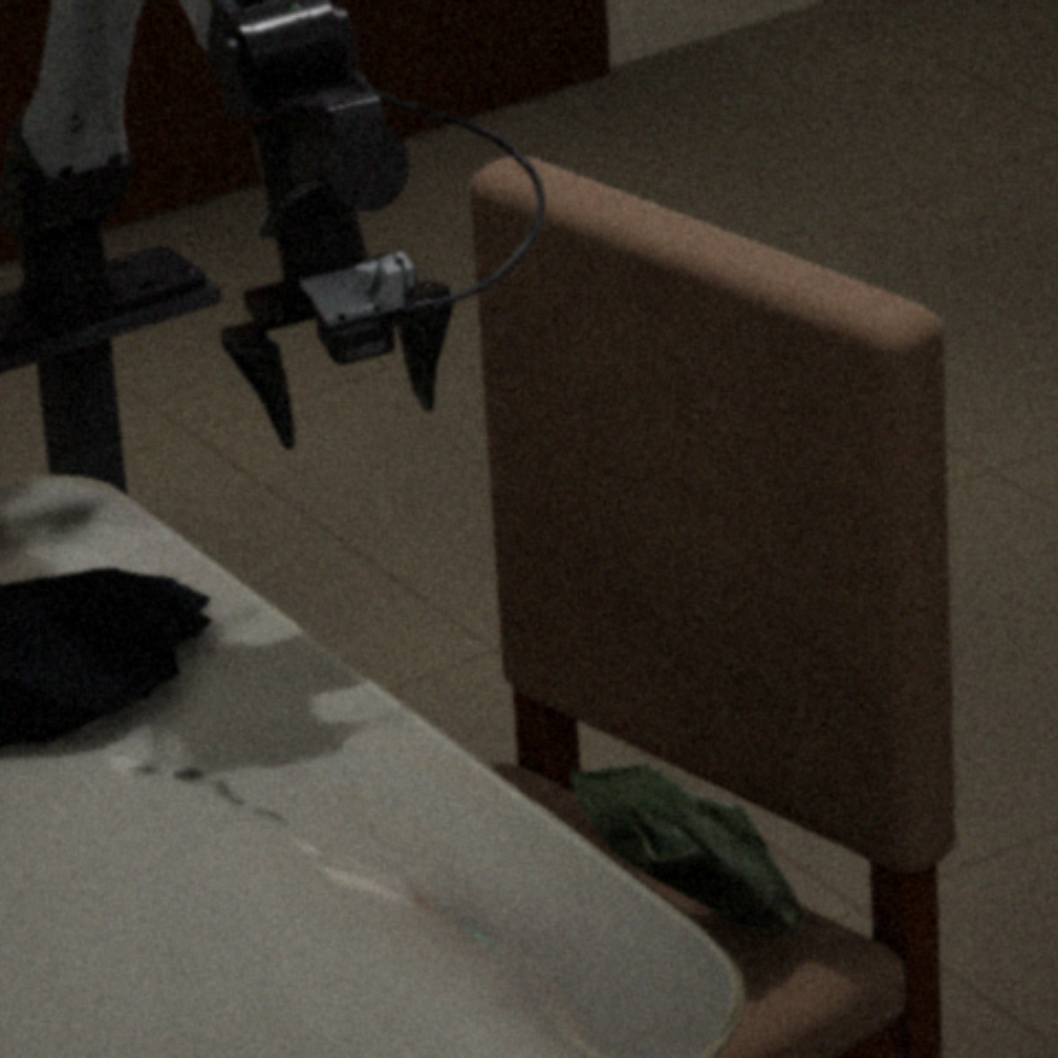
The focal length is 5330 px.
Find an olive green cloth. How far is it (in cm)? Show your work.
Position in the image: (651, 829)
Endpoints: (571, 772), (797, 897)
Span in the image = sqrt((797 - 571)^2 + (897 - 772)^2) = 258 px
True span: about 19.2 cm
Distance from the camera = focal length * true span / span in the image = 5330 * 19.2 / 258 = 396.7 cm
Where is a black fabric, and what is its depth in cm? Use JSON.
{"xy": [93, 631], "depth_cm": 351.9}
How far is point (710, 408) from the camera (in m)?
3.69
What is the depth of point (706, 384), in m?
3.69
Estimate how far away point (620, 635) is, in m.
3.87
